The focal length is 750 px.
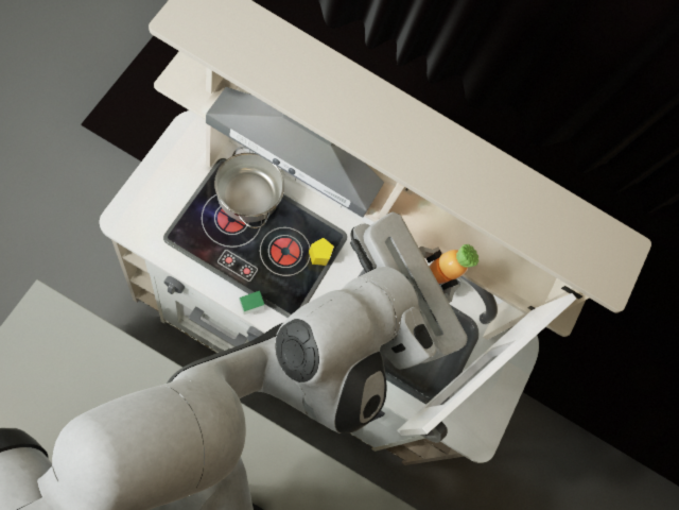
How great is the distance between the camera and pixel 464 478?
5.978 feet

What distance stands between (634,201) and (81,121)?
154.1cm

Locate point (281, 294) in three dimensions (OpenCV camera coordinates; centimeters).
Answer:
(-10.1, 7.0, 130.7)

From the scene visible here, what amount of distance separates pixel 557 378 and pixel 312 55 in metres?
1.254

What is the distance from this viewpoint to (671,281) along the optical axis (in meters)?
2.081

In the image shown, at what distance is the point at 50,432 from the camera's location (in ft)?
4.222

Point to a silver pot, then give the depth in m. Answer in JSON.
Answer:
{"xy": [238, 194], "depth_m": 1.348}

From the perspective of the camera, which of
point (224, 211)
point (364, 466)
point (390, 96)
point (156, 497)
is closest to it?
point (156, 497)

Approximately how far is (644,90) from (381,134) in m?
1.098

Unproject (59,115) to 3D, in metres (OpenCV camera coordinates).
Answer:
(-0.722, -0.360, 1.927)

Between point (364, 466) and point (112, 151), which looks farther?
point (112, 151)

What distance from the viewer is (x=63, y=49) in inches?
78.13

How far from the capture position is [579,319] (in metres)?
1.998

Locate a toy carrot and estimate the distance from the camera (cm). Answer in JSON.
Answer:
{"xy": [453, 264], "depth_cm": 99.9}

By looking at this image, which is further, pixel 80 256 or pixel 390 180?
pixel 80 256

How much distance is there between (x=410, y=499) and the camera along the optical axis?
1.785 m

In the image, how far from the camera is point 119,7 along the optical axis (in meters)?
2.051

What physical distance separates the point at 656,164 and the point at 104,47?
149.4 cm

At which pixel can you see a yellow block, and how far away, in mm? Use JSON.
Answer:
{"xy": [323, 255], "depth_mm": 1300}

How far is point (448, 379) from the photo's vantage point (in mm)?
1323

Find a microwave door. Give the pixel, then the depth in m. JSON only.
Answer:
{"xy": [437, 408], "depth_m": 0.943}

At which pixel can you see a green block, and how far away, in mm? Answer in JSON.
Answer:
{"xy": [246, 304], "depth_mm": 1255}
